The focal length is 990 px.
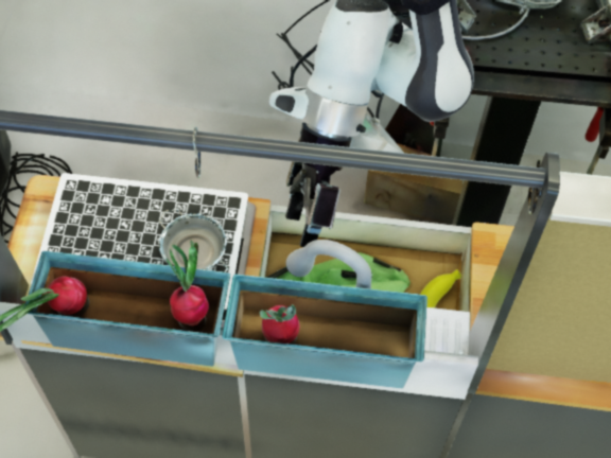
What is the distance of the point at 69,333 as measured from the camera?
134.5 cm

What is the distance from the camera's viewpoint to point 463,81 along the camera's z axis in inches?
51.03

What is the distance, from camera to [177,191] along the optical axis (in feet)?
5.061

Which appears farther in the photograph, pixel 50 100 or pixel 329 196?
pixel 50 100

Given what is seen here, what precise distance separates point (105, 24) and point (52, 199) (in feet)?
3.518

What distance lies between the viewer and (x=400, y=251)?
164.3 cm

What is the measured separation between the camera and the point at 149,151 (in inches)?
91.96

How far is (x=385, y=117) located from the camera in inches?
94.60

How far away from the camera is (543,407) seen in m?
1.457

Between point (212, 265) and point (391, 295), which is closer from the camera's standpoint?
point (391, 295)

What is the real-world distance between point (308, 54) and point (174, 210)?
1.013 ft

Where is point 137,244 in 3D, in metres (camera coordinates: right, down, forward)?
(-0.256, 0.023, 1.497)

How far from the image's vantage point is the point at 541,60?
1.540 metres

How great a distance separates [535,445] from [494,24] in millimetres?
676

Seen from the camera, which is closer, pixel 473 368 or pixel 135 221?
pixel 473 368

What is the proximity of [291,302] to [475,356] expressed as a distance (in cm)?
26.2

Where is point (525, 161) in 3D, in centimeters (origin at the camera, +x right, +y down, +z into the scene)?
(51.9, -15.9, 234.3)

